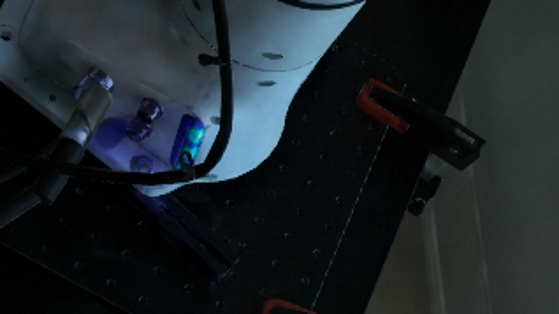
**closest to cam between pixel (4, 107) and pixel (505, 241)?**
Pixel (4, 107)

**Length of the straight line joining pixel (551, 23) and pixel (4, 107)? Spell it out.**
Nine hundred eighty-nine millimetres

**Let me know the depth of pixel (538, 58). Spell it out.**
One thousand six hundred twenty-seven millimetres

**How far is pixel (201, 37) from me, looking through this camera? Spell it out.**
Seven hundred five millimetres

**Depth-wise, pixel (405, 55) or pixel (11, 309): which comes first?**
Pixel (11, 309)

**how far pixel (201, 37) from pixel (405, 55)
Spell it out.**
Three hundred twenty-four millimetres

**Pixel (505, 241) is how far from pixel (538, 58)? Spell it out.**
Two hundred sixty-seven millimetres

